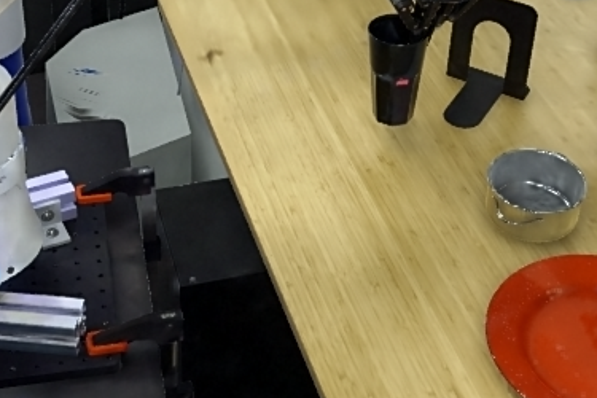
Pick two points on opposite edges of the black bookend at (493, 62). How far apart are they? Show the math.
Real size ≈ 12.2 cm
Opposite edges: (447, 57), (530, 66)
Size in pixels = √((530 − 447)² + (66 − 57)²) = 83 px
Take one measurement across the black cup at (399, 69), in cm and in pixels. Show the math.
Real size ≈ 6.3 cm
Opposite edges: (370, 69), (421, 69)
Size in pixels = 421 − 370 = 51 px
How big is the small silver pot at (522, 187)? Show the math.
Real size ≈ 12.2 cm
Opposite edges: (487, 192), (584, 197)
Size in pixels = √((584 − 487)² + (197 − 192)²) = 97 px
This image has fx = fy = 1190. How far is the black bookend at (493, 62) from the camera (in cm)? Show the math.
Distance from the camera = focal length × real size / size in pixels = 1190 × 12.2 / 83 = 174.9 cm
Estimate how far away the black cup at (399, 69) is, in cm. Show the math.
Distance from the camera = focal length × real size / size in pixels = 1190 × 6.3 / 51 = 147.0 cm
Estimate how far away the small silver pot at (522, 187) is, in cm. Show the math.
Distance from the camera = focal length × real size / size in pixels = 1190 × 12.2 / 97 = 149.7 cm
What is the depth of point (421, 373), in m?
1.254
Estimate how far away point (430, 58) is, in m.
1.742
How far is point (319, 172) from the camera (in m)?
1.513
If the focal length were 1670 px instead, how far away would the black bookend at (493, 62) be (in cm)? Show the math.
Distance from the camera = focal length × real size / size in pixels = 1670 × 12.2 / 83 = 245.5 cm
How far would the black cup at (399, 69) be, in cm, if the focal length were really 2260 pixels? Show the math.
Distance from the camera = focal length × real size / size in pixels = 2260 × 6.3 / 51 = 279.2 cm
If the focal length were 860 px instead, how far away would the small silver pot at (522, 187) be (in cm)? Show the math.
Distance from the camera = focal length × real size / size in pixels = 860 × 12.2 / 97 = 108.2 cm
